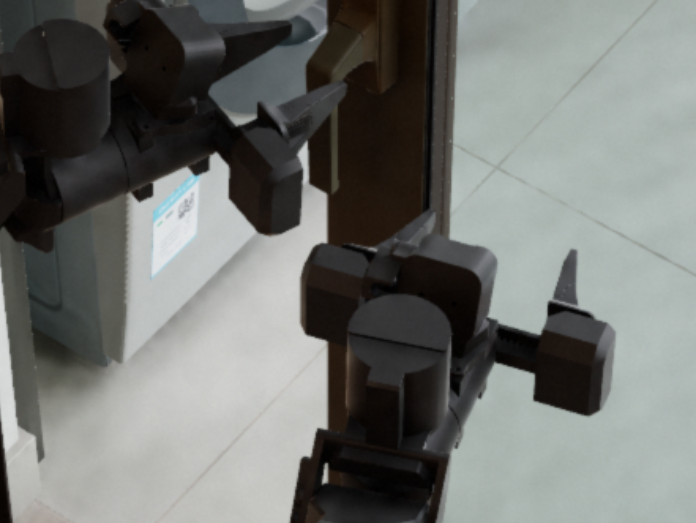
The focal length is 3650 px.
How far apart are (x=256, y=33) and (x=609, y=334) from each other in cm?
33.6

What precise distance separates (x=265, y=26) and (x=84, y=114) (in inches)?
7.55

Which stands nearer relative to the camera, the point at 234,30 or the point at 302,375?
the point at 234,30

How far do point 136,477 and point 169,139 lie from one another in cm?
122.4

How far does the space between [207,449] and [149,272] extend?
0.595 ft

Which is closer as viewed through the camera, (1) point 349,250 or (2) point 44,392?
(1) point 349,250

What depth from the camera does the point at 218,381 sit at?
3474mm

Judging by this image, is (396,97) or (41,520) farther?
(41,520)

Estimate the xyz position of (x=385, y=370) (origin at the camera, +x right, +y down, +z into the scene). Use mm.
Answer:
(21, 59, 1975)

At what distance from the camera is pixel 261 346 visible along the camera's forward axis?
11.488 feet

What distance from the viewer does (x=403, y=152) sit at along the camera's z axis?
7.850 feet

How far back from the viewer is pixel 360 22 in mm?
2283

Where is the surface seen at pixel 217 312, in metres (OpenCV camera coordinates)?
(-0.127, 0.049, 3.529)

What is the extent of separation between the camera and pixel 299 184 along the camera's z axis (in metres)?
2.193

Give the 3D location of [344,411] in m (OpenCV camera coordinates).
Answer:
(-0.002, 0.109, 2.646)

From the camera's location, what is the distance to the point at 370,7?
227.7 centimetres

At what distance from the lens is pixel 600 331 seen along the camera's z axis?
208.9cm

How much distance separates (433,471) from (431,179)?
0.430 m

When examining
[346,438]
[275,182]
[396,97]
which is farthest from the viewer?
[396,97]

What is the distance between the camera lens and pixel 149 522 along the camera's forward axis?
3365mm

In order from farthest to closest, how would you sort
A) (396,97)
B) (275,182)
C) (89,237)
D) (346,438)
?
(89,237) > (396,97) > (275,182) > (346,438)

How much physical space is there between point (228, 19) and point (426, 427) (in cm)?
121.0

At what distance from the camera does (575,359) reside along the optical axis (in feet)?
6.841
